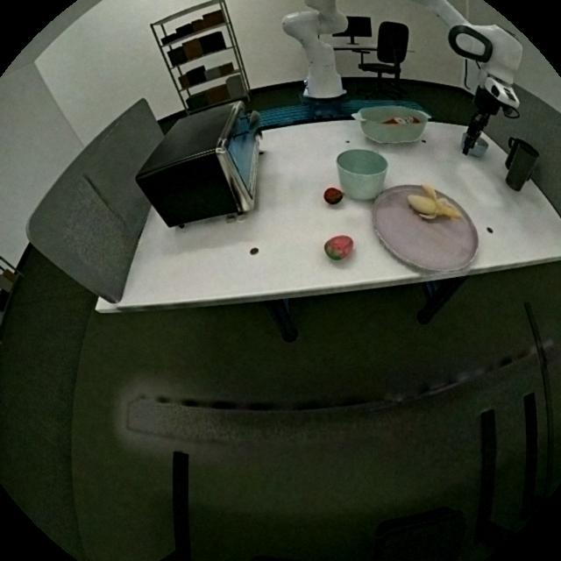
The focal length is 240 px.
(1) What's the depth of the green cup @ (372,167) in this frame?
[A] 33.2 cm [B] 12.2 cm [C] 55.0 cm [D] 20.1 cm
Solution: C
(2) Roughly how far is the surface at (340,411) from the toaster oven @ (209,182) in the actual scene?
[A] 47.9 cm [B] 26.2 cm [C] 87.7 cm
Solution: C
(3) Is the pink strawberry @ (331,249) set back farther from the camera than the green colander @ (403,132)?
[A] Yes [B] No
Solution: B
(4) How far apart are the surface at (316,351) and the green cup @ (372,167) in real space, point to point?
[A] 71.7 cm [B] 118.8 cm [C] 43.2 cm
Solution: A
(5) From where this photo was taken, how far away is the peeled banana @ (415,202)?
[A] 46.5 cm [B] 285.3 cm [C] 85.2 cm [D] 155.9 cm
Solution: A
